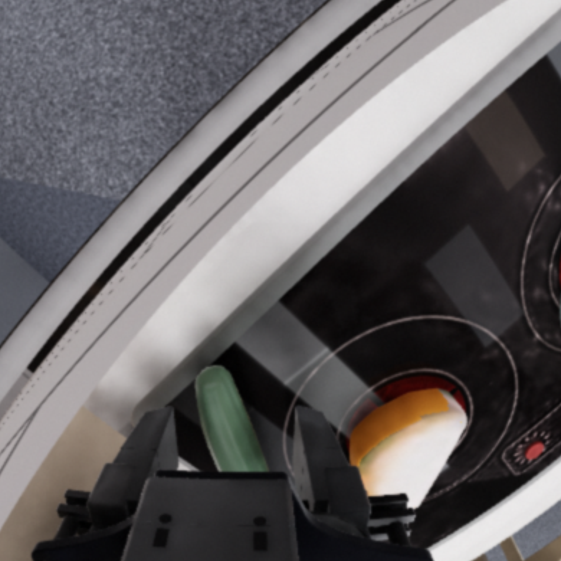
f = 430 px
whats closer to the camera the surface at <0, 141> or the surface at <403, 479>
surface at <403, 479>
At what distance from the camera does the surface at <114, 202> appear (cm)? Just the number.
64.9
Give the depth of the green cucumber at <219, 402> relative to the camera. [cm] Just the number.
14.0
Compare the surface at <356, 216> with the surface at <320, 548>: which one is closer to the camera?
surface at <320, 548>
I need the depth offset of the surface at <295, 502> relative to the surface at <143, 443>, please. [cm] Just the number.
-4.2
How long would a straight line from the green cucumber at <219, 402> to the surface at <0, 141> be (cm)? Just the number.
69.1
